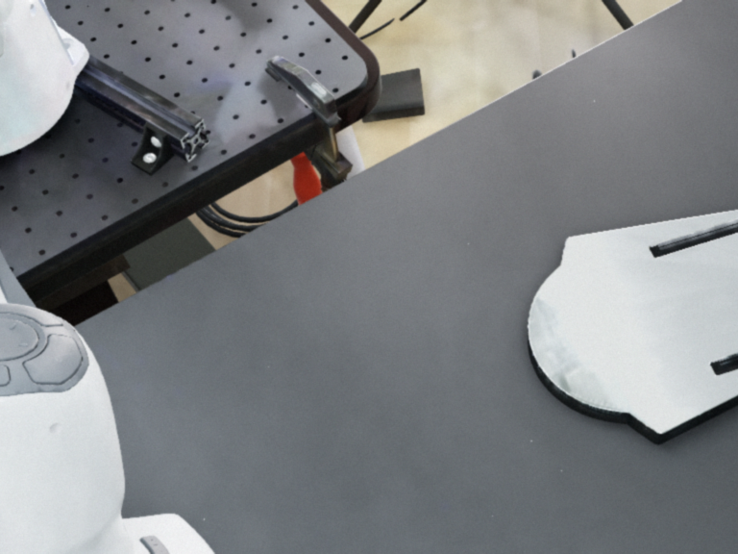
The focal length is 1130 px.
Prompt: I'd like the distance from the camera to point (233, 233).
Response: Around 1869 mm.

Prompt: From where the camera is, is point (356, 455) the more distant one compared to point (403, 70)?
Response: no

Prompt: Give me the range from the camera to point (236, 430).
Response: Point (236, 430) sits about 866 mm away.

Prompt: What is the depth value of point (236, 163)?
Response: Somewhere near 1023 mm.

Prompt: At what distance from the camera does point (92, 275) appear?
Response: It's about 1092 mm away.

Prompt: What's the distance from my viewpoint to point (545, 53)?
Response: Approximately 2064 mm.

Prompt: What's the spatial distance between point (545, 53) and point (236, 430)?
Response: About 1375 mm, straight-line.

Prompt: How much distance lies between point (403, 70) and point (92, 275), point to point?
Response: ~1105 mm

